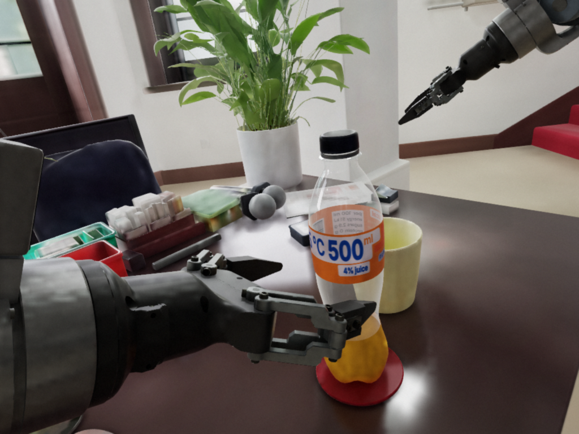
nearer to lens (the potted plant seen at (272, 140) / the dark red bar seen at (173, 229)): the dark red bar
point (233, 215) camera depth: 790mm
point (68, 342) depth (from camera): 144mm
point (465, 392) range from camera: 341mm
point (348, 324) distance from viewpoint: 228mm
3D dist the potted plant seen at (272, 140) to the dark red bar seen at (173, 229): 319mm
